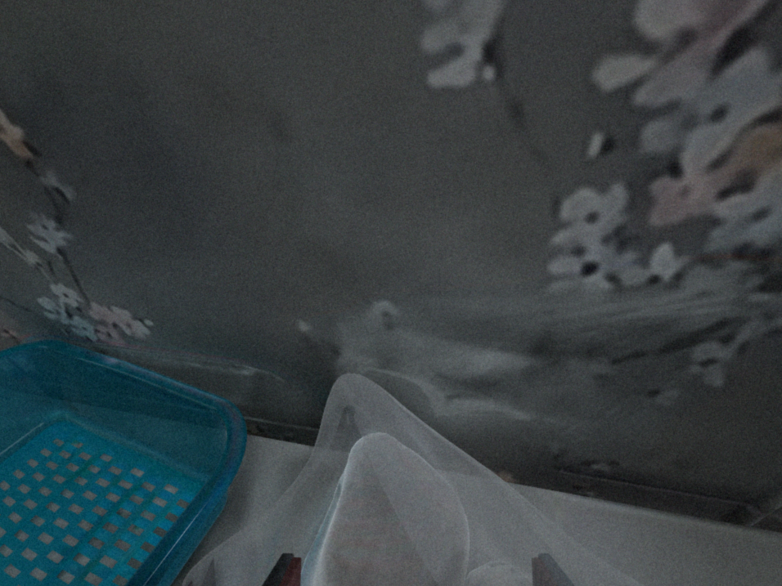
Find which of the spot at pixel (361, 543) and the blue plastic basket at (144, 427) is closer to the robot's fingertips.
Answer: The spot at pixel (361, 543)
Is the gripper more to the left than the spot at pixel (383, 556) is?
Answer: Nope
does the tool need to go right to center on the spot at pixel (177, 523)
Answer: Nope
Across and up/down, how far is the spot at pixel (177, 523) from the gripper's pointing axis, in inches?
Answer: Left 4.9 inches, then down 0.6 inches
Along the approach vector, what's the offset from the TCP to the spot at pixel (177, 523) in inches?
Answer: Approximately 2.0 inches
